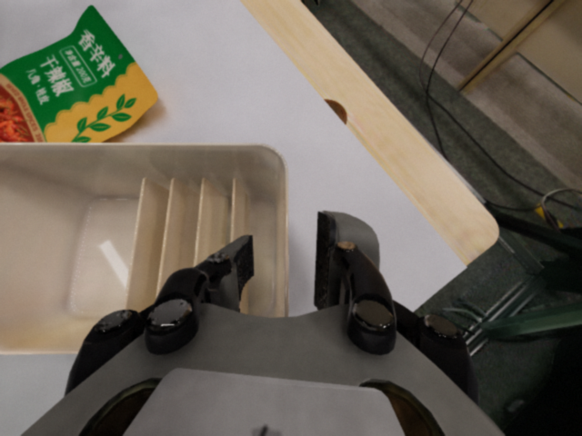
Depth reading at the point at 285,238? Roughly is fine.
The depth is 12 cm.
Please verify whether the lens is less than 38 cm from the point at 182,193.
yes
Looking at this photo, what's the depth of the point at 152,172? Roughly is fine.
Its depth is about 16 cm.
